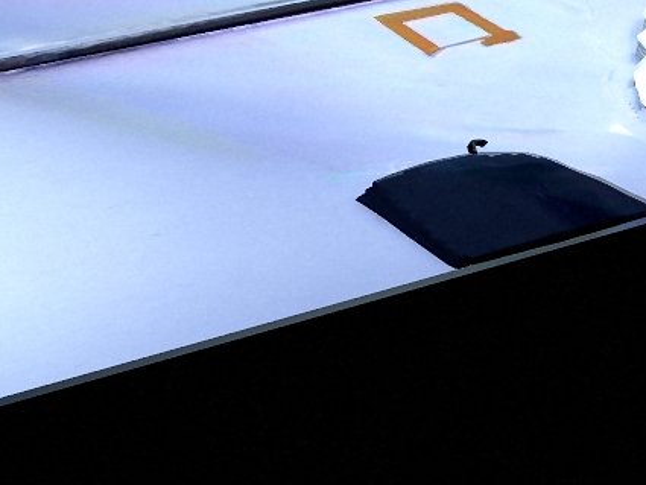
### From the camera's point of view, is the dark garment at (437, 215) more than 20 ft away?
no

### Roughly how far is the dark garment at (437, 215) from the spot at pixel (558, 370) in the actual scene? Use feet.
3.3

### Let me know the depth of the spot at pixel (551, 355). Use feet.
15.2

### Depth-wise, the spot at pixel (493, 168) or the spot at pixel (558, 370): which comes first?
spot at pixel (493, 168)

